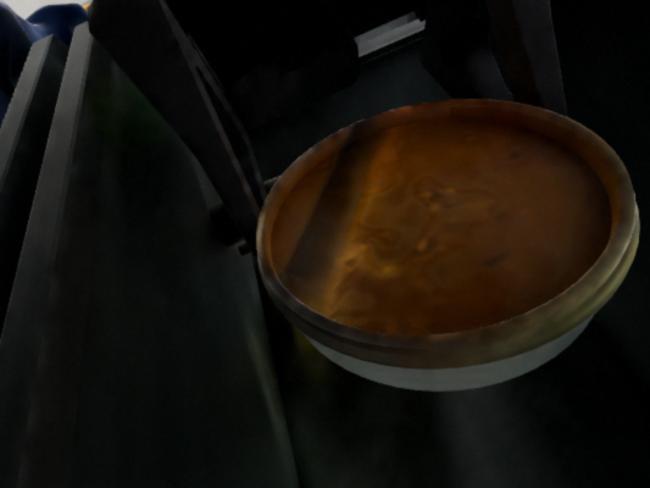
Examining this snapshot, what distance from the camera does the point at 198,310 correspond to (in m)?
0.104

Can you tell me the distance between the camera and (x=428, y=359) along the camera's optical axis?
0.052 m

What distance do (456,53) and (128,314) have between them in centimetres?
12.9

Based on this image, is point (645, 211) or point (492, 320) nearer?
point (492, 320)

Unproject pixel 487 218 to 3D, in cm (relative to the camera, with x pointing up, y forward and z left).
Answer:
(0.5, 7.0, -3.2)

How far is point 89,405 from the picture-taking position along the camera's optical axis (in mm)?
54

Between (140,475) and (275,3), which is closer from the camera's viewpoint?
(140,475)

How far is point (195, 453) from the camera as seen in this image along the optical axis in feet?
0.252

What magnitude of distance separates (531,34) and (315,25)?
0.261 feet

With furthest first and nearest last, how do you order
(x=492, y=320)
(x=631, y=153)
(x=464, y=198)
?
(x=631, y=153) → (x=464, y=198) → (x=492, y=320)

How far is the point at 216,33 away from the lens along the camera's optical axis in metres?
0.123

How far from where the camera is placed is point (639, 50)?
3.49 inches

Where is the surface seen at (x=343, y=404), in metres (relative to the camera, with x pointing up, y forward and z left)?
(-0.068, 0.145, -0.007)

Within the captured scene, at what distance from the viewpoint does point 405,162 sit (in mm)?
90

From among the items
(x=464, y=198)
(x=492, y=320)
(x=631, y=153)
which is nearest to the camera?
(x=492, y=320)

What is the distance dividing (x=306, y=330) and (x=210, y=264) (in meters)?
0.077

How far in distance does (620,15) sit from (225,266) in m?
0.143

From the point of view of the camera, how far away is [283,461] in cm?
12.7

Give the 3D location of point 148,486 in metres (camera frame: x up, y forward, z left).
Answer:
(-0.044, 0.060, 0.032)

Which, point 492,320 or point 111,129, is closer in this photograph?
point 492,320

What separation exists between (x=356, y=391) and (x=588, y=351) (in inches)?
3.53

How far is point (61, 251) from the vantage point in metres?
0.058

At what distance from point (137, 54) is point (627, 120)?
0.422ft
